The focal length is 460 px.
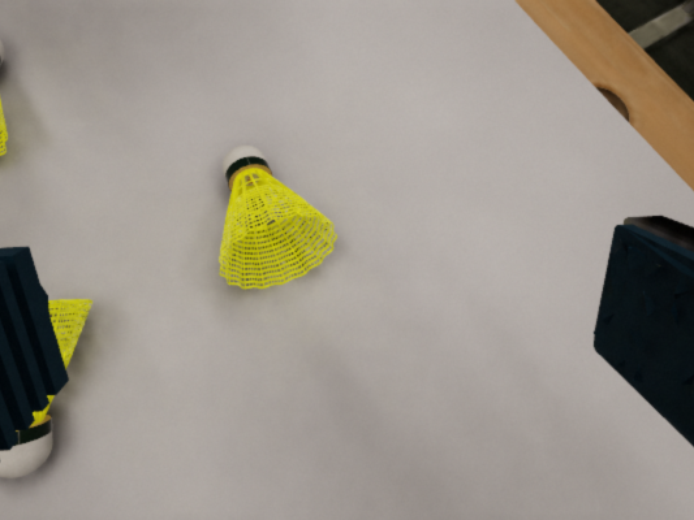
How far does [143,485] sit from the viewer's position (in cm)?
22.7

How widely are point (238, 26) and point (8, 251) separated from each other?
30.2 cm

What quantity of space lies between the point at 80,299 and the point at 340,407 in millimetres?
150

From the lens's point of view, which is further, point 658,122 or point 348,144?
point 658,122

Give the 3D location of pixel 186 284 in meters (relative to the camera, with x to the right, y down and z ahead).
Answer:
(-0.091, 0.014, 0.261)

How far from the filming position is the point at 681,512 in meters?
0.275

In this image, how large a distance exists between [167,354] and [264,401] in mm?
59

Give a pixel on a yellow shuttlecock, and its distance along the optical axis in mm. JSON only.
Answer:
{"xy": [245, 167], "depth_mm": 259}

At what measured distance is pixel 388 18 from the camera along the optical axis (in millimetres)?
346

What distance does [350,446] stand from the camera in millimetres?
251

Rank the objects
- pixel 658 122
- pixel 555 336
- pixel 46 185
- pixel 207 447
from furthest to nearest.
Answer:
pixel 658 122 > pixel 555 336 > pixel 46 185 > pixel 207 447

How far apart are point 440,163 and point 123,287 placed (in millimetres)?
215

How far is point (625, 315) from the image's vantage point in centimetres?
7.0

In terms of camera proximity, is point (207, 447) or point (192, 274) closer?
point (207, 447)

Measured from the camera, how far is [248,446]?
24.2cm

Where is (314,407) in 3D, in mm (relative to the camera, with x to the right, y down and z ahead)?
(-18, 81, 254)

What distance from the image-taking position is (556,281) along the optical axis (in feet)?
1.004

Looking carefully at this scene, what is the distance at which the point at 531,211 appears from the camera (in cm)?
31.9
